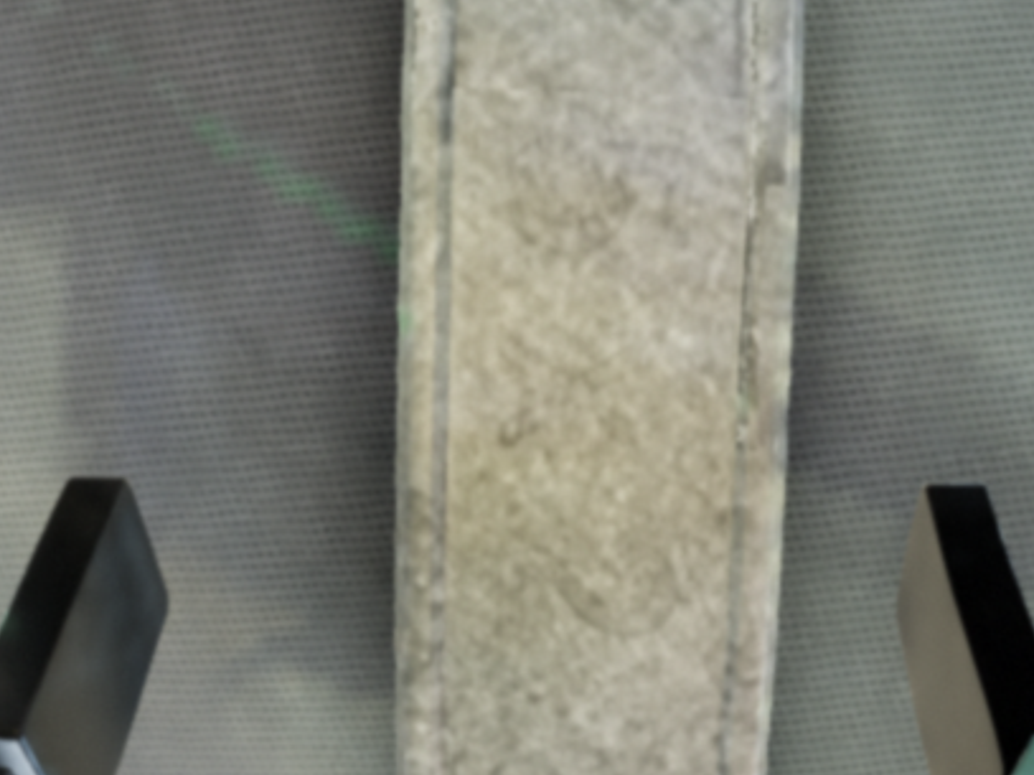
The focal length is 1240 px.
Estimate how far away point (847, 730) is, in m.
0.184
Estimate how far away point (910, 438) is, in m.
0.184
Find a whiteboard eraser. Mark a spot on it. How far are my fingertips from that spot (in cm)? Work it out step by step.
Where the fingertips would meet: pixel (528, 469), depth: about 14.2 cm
Whiteboard eraser: pixel (552, 484), depth: about 15.7 cm
Ahead = object depth - fingertip depth = 15.7 - 14.2 = 1.5 cm
Right of the fingertips: about 0.2 cm
Down from the fingertips: about 0.4 cm
Distance = sqrt(ahead^2 + right^2 + down^2) = sqrt(1.5^2 + 0.2^2 + 0.4^2) = 1.6 cm
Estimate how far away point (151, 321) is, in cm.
18.4
